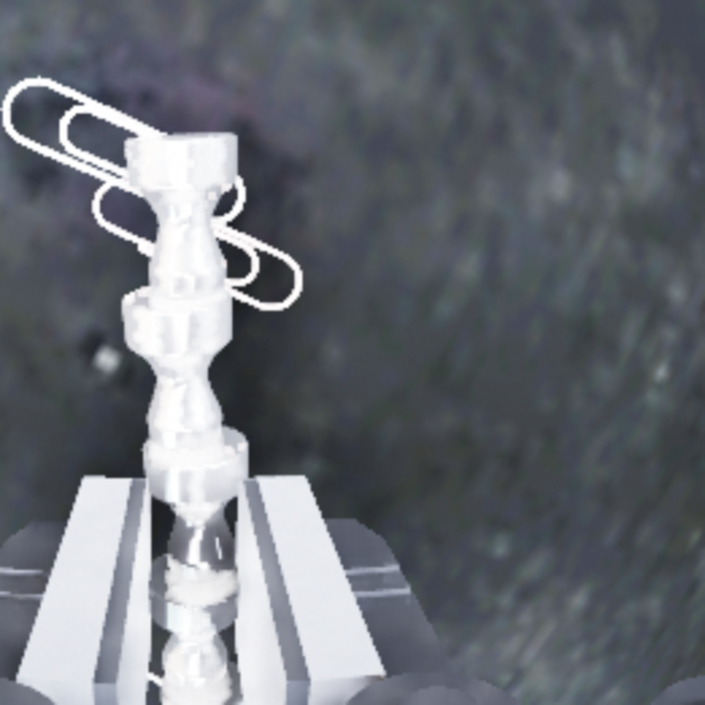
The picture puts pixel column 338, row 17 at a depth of 8.9 centimeters.
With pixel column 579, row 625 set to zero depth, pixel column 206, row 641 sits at -3.7 centimeters.
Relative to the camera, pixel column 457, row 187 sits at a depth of 9.8 centimeters.
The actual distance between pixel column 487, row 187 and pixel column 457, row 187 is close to 0.4 centimeters.
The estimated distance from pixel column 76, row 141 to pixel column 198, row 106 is 1.5 centimeters.
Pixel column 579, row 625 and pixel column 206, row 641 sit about 6.6 centimeters from each other.
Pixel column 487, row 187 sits 9.8 centimeters from the camera.
